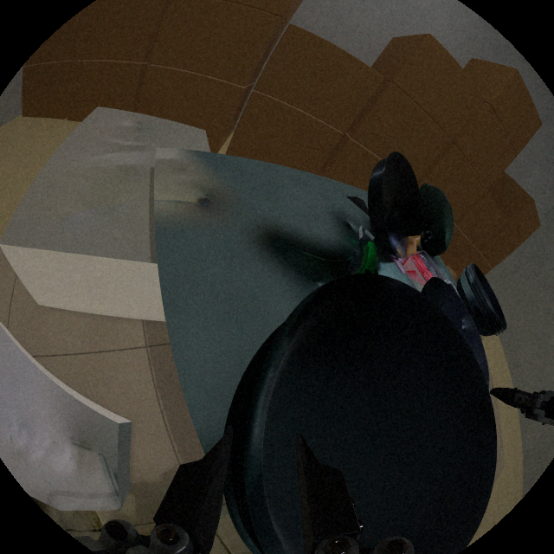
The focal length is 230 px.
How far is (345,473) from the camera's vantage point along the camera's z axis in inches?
6.02

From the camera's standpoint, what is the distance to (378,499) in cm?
13.7

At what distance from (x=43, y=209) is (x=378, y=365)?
62.8 centimetres

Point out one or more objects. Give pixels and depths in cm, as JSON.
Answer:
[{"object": "clear box", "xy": [411, 265], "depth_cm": 56.8}, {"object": "black wok", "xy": [389, 177], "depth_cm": 64.7}]

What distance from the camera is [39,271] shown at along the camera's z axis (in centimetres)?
26.5

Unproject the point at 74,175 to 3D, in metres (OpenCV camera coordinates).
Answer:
(-0.459, -0.231, 0.335)

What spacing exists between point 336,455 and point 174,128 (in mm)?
920

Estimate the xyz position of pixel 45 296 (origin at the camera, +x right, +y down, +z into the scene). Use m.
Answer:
(-0.528, 0.044, 0.326)

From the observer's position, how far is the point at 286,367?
6.91 inches

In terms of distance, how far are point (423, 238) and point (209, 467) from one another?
35.76 inches

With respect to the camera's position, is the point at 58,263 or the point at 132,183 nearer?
the point at 58,263

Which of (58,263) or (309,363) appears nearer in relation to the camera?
(309,363)

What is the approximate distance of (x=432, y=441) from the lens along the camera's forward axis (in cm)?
19.1

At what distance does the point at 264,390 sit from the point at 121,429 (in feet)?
1.122

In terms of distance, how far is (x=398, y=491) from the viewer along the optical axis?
14.5cm

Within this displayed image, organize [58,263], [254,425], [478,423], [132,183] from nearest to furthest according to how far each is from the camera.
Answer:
[254,425] < [478,423] < [58,263] < [132,183]

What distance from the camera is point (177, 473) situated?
4.9 centimetres

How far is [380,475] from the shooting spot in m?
0.157
